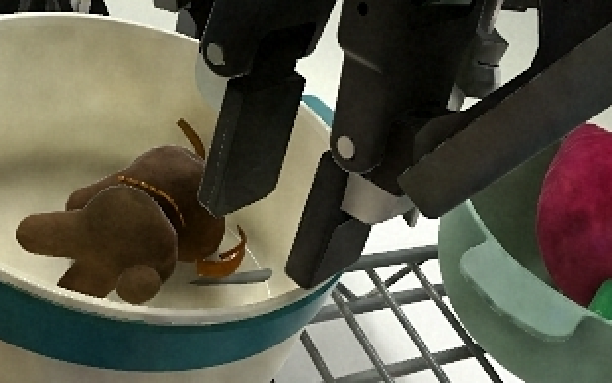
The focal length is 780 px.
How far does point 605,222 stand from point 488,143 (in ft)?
0.482

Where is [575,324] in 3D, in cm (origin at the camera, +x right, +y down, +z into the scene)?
(7.6, 3.8, 21.5)

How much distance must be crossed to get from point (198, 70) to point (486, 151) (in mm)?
81

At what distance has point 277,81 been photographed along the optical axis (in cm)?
18.6

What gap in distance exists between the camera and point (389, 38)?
0.139 m

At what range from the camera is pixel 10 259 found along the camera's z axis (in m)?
0.247

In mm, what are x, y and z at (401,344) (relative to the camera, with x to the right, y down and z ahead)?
(162, 257, 1306)

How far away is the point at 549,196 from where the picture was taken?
0.906 feet

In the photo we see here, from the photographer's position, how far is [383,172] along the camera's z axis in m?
0.160

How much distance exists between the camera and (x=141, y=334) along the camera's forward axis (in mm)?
174

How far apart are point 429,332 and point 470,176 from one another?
1.245 meters

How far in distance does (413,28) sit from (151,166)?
122 millimetres

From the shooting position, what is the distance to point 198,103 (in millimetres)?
279

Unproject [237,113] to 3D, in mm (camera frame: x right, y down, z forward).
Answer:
(-15, -18, 181)

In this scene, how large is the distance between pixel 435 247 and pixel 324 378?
8.3 centimetres

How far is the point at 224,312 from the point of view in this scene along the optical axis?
17.9 centimetres

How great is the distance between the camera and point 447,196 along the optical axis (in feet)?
0.471

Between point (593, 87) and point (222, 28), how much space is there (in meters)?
0.085
